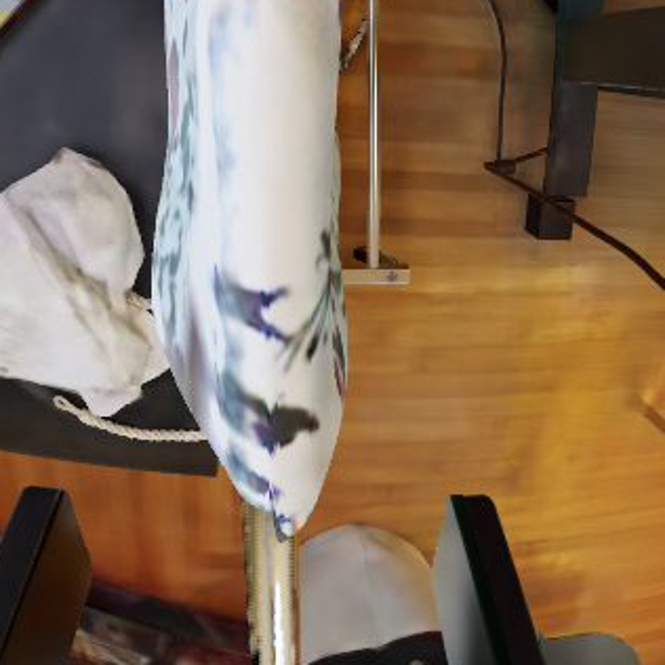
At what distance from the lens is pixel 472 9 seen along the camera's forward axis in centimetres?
91.1

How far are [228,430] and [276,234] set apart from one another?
62mm

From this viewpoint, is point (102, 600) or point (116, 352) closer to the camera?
point (116, 352)

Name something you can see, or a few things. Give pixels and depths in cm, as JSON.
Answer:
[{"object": "floral cloth", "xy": [228, 255], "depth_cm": 15.4}]

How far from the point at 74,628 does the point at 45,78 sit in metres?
0.554

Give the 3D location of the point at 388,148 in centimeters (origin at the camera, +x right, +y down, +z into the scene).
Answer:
(9.3, -29.9, 99.8)

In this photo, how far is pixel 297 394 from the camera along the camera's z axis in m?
0.170

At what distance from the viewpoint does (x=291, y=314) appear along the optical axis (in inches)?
6.27

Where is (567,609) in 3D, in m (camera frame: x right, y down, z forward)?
(0.616, 0.753, 1.503)

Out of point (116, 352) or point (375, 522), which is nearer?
point (116, 352)

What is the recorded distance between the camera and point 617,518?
1380mm

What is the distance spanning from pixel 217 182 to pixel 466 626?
114mm

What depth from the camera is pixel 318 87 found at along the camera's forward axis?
142mm

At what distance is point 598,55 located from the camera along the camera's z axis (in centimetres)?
75.3

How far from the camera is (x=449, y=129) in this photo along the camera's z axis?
3.251ft

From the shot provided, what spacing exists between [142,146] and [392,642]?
906 millimetres

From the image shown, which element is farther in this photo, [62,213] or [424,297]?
[424,297]

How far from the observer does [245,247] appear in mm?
151
